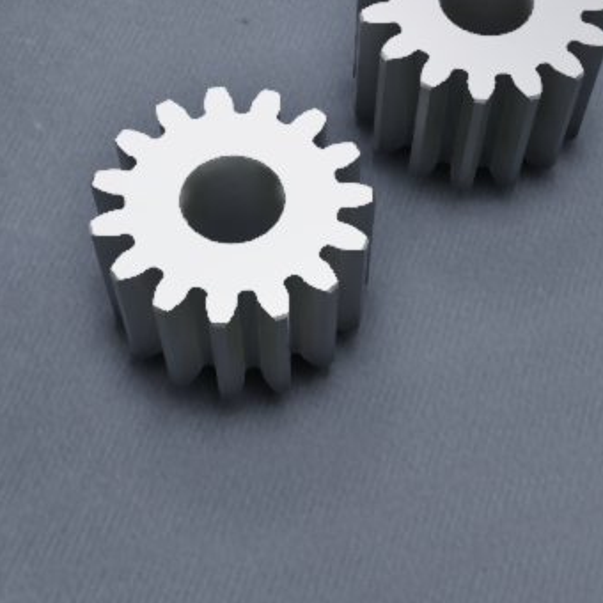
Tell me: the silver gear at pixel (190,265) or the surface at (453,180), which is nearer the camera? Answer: The silver gear at pixel (190,265)
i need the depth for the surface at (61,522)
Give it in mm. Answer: About 179 mm
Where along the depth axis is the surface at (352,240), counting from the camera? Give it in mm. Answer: About 173 mm
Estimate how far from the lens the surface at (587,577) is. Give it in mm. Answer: About 175 mm
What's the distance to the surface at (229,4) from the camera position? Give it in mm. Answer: About 228 mm
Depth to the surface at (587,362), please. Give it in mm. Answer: About 192 mm
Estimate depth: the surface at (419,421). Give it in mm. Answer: About 187 mm
